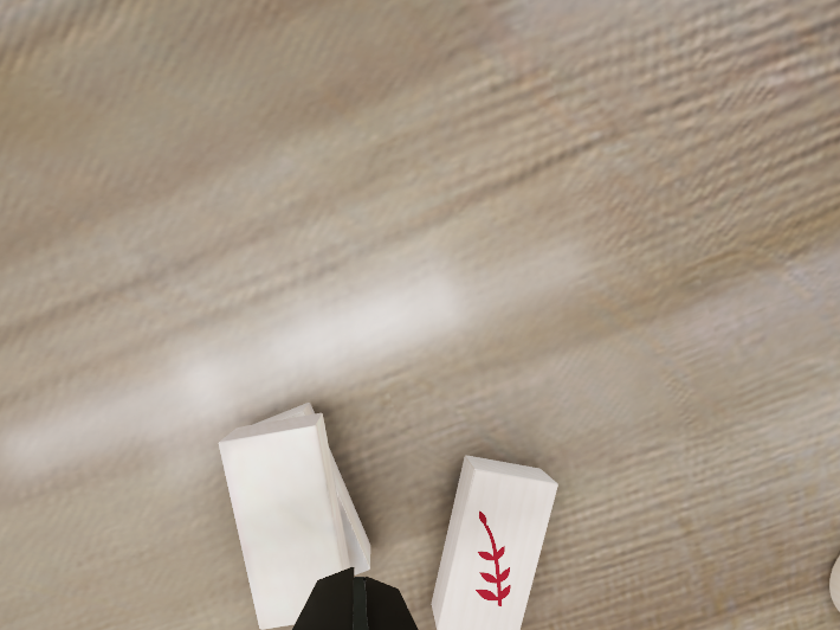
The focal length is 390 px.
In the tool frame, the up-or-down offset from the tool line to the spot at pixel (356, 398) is 3.9 centimetres up.
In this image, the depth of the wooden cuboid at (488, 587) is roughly 13.4 centimetres.
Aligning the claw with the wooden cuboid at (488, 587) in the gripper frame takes 4.3 centimetres to the right and 2.4 centimetres down.
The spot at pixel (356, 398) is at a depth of 14.0 centimetres.
